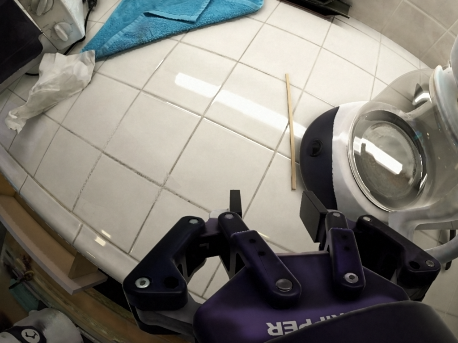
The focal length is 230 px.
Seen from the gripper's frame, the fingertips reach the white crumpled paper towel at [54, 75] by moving 34 cm to the left, 14 cm up and 20 cm forward.
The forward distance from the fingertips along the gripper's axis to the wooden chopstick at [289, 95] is 19 cm.
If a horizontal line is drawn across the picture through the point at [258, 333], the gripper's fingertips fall above it.
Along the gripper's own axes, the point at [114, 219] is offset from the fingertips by 19 cm to the left, 8 cm down and 10 cm forward.
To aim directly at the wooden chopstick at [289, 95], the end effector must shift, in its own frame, up.
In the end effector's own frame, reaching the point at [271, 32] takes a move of 5 cm to the right, 20 cm up and 26 cm forward.
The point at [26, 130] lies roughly 45 cm from the fingertips.
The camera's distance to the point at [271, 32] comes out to 36 cm.
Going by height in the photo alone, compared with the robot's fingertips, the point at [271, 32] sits higher.
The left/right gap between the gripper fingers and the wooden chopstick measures 6 cm to the right.
